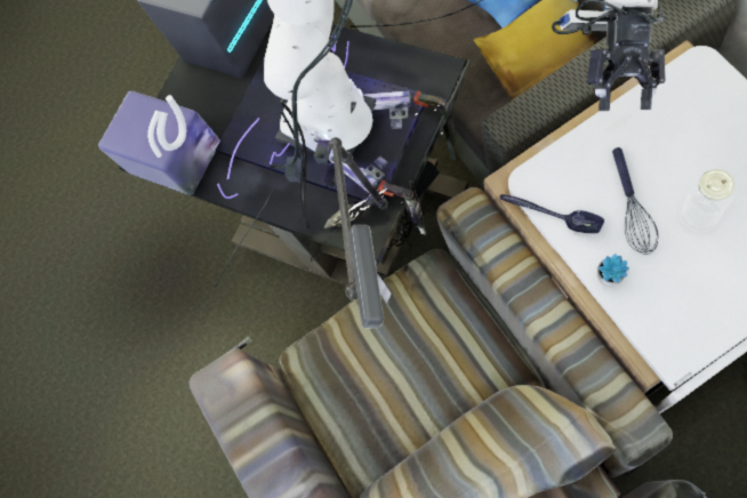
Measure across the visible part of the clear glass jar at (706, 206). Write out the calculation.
Physical span ≈ 8.5 cm
Edges: (686, 196), (722, 214)
Span in the image = sqrt((722 - 686)^2 + (214 - 196)^2) = 40 px
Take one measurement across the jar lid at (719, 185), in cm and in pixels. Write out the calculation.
Physical span ≈ 6.8 cm
Edges: (698, 185), (734, 185)
Span in the image = 734 - 698 = 36 px
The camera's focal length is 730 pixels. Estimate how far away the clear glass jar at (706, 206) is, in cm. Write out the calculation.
Distance = focal length * physical span / span in the image = 730 * 8.5 / 40 = 155.1 cm
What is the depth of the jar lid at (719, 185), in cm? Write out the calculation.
Distance = focal length * physical span / span in the image = 730 * 6.8 / 36 = 137.9 cm
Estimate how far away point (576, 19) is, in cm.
127.8
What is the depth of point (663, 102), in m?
1.717
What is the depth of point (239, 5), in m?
1.753
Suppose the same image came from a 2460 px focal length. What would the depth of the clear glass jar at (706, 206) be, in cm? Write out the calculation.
Distance = focal length * physical span / span in the image = 2460 * 8.5 / 40 = 522.8 cm
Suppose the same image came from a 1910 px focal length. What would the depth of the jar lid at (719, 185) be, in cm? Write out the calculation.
Distance = focal length * physical span / span in the image = 1910 * 6.8 / 36 = 360.8 cm
